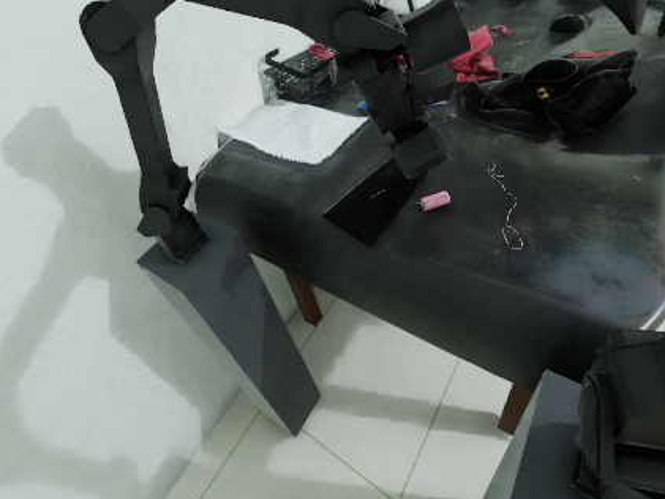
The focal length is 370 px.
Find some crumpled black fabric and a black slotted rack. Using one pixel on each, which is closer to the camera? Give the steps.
Crumpled black fabric: at (542, 95), depth ≈ 69.7 cm
Black slotted rack: at (283, 79), depth ≈ 92.8 cm
Compare the depths: 69.7 < 92.8
Closer: crumpled black fabric
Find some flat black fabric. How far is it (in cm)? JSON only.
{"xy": [349, 217], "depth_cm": 63.0}
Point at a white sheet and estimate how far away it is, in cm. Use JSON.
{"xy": [311, 128], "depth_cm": 85.9}
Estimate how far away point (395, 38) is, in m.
0.382
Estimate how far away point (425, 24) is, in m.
0.395
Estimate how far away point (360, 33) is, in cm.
37.9
